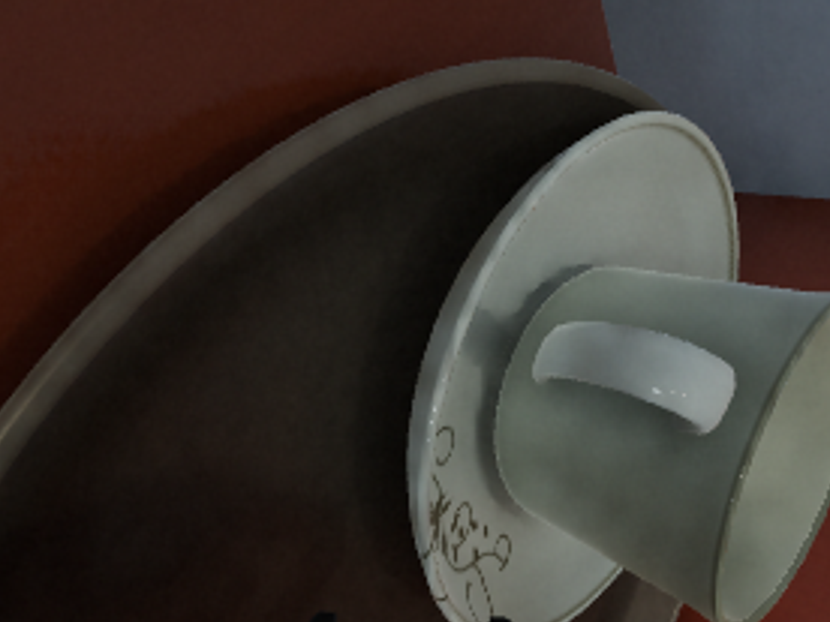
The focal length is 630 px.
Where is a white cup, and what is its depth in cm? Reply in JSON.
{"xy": [660, 386], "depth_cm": 9.4}
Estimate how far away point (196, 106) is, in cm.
9.7
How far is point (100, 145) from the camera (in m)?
0.090
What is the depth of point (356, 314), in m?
0.126
